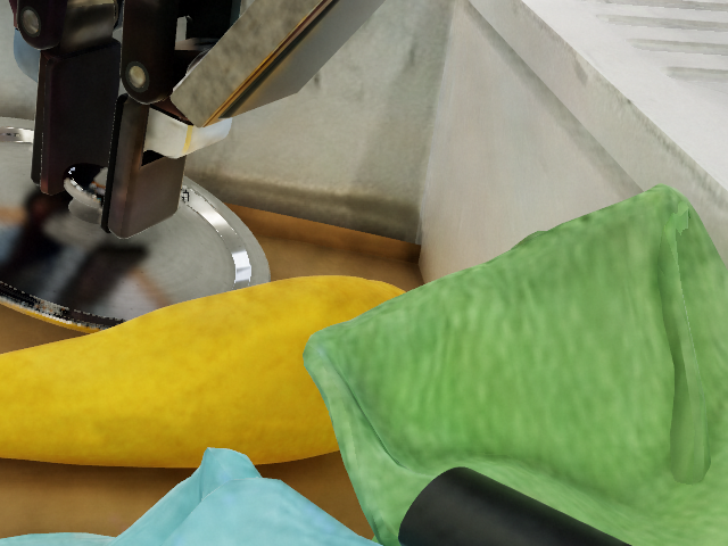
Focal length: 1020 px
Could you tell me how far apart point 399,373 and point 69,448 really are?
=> 3.6 inches
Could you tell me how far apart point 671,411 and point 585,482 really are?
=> 0.5 inches
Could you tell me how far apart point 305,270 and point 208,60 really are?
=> 4.5 inches
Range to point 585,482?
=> 4.9 inches
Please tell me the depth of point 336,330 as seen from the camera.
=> 5.1 inches
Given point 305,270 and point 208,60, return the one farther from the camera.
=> Point 305,270
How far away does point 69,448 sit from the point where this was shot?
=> 7.5 inches
